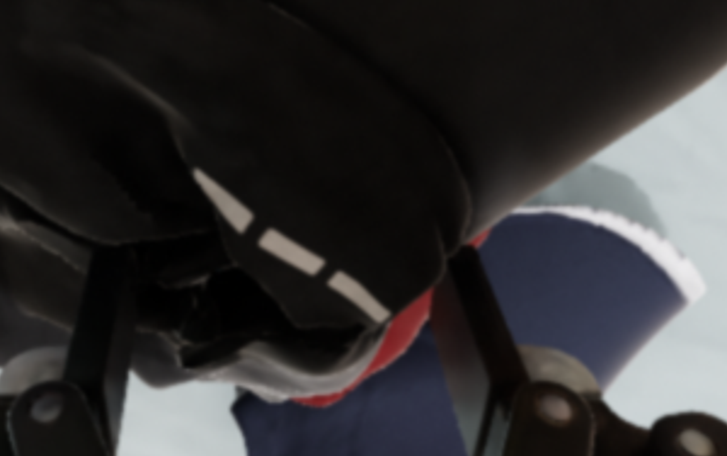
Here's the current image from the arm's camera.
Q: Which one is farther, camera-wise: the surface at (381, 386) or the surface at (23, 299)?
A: The surface at (381, 386)
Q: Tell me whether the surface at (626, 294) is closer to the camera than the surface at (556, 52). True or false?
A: False
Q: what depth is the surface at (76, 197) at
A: About 13.7 cm
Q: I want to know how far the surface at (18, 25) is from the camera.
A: About 11.4 cm
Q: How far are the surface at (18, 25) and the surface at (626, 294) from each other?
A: About 29.1 cm
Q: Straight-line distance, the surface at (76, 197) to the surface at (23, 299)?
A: About 8.7 cm
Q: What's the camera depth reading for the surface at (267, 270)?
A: About 13.9 cm
